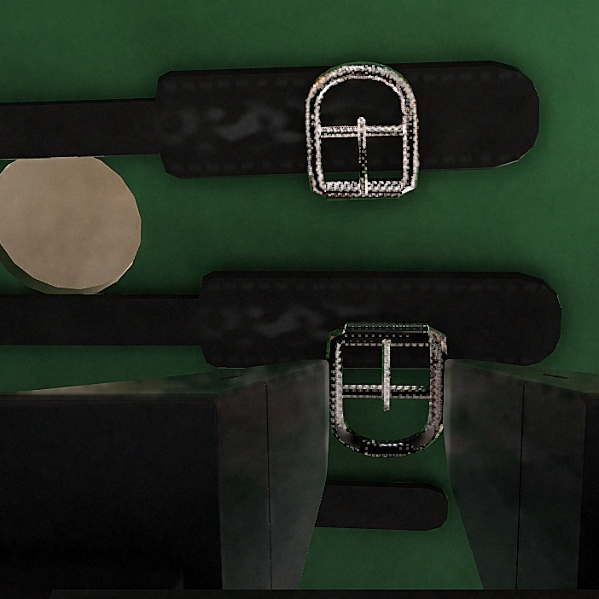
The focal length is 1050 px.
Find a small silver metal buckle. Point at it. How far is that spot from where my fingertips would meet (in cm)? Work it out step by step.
Where the fingertips would meet: pixel (389, 383), depth ≈ 16.7 cm
Small silver metal buckle: pixel (311, 107), depth ≈ 17.4 cm
Ahead = object depth − fingertip depth = 17.4 − 16.7 = 0.7 cm
Right of the fingertips ≈ -1.3 cm
Down from the fingertips ≈ -4.4 cm
Distance = √(ahead² + right² + down²) = √(0.7² + (-1.3)² + (-4.4)²) = 4.6 cm
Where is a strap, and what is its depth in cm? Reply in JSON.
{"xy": [224, 134], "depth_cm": 17.9}
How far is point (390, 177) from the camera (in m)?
0.18
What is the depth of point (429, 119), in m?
0.18
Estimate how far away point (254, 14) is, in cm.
17.6
